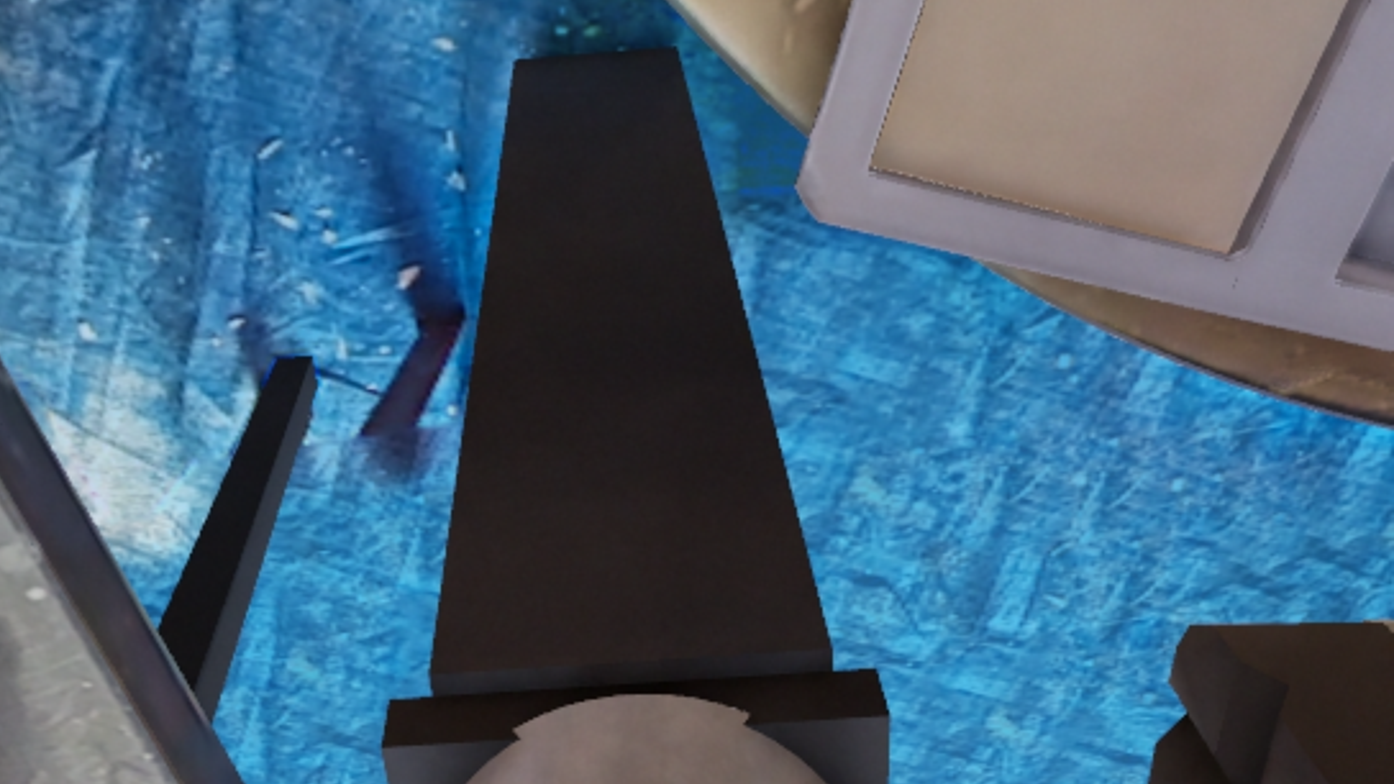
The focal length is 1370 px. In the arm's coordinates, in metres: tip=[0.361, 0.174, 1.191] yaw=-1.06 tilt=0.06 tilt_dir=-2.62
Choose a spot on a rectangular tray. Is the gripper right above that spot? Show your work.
Rectangular tray: pixel (1328, 193)
Going straight down, the gripper lands: above the picture
Gap right in the picture ≈ 0.205 m
Gap up in the picture ≈ -0.075 m
Picture right, in the arm's axes = (cos(yaw), sin(yaw)) = (cos(-1.06), sin(-1.06)) = (0.489, -0.872)
Picture up, in the arm's axes = (-sin(yaw), cos(yaw)) = (0.872, 0.489)
Move = gap right · picture right + gap up · picture up = 0.205 · (0.489, -0.872) + (-0.075) · (0.872, 0.489) = (0.035, -0.215) m
Target = tip + move = (0.361, 0.174) + (0.035, -0.215) = (0.396, -0.041) m
Distance to move = √(0.035² + (-0.215)²) = 0.218 m
Lined up (within 0.02 m)? 0.218 ≥ 0.02, so no
